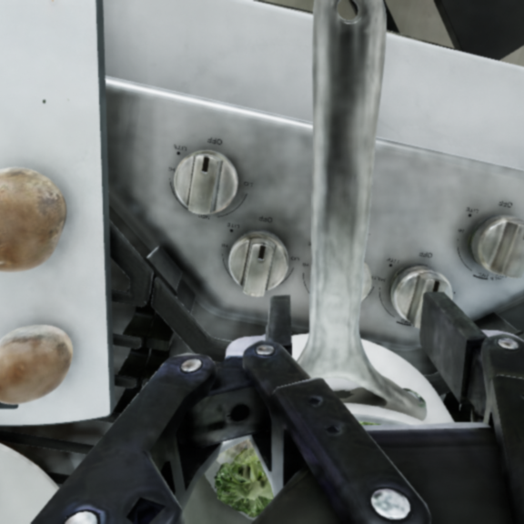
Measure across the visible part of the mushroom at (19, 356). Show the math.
True size ≈ 4.7 cm
Opposite edges: (1, 338), (53, 390)
Apparent size = √((53 - 1)² + (390 - 338)²) = 74 px
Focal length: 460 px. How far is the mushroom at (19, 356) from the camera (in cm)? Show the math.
Distance = focal length · true size / apparent size = 460 · 4.7 / 74 = 29.2 cm
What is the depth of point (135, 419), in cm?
9.6
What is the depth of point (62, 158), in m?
0.28
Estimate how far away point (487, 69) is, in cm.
32.0
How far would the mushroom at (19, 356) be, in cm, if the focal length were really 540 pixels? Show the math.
Distance = focal length · true size / apparent size = 540 · 4.7 / 74 = 34.3 cm
